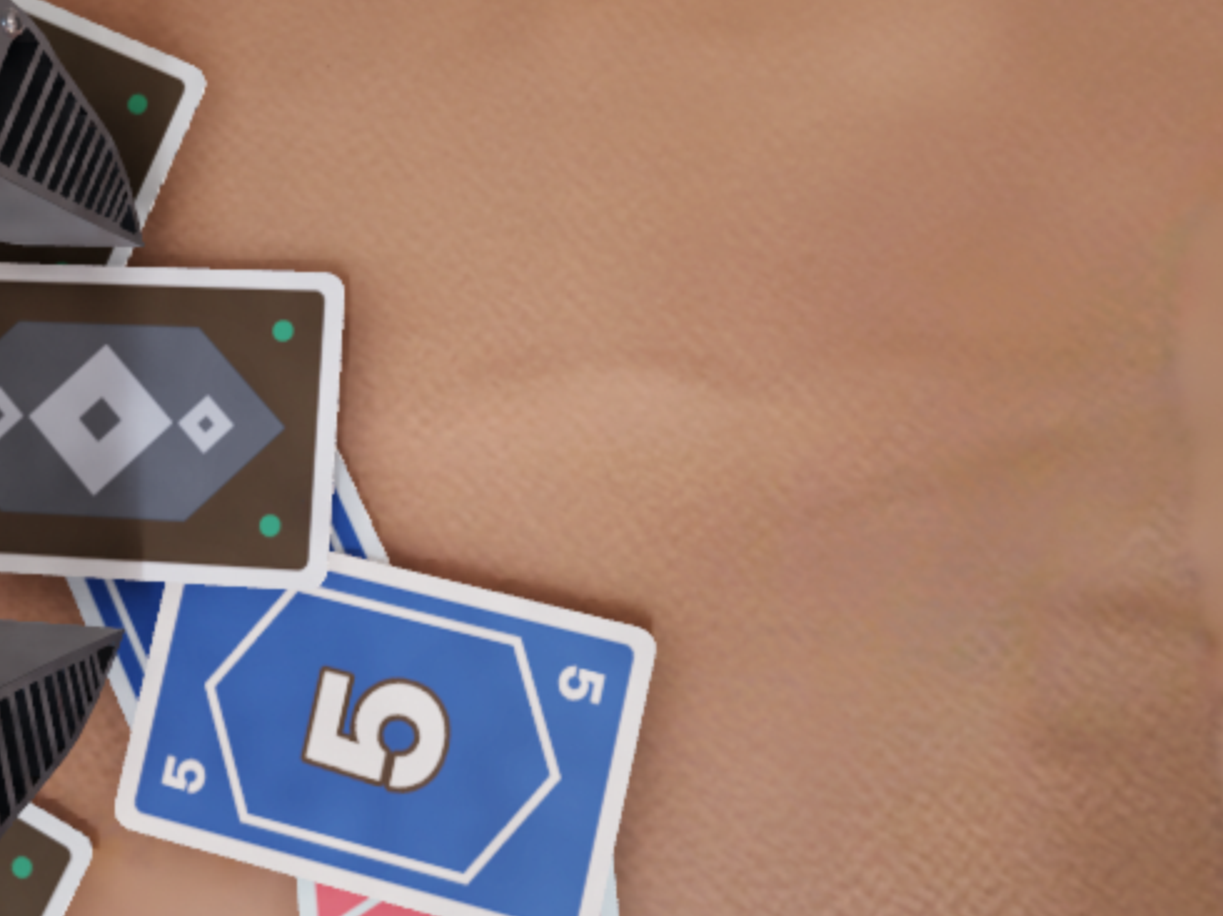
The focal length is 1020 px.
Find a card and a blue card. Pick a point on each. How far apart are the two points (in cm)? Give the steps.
Card: pixel (203, 467), depth ~ 17.3 cm
Blue card: pixel (335, 760), depth ~ 17.0 cm
Offset across the image ~ 5.4 cm
Depth offset = 17.3 - 17.0 = 0.3 cm
Distance = sqrt(offset across the image**2 + depth offset**2) = sqrt(5.4**2 + 0.3**2) = 5.4 cm
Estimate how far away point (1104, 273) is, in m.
0.167
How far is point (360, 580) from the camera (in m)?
0.171
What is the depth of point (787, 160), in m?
0.173
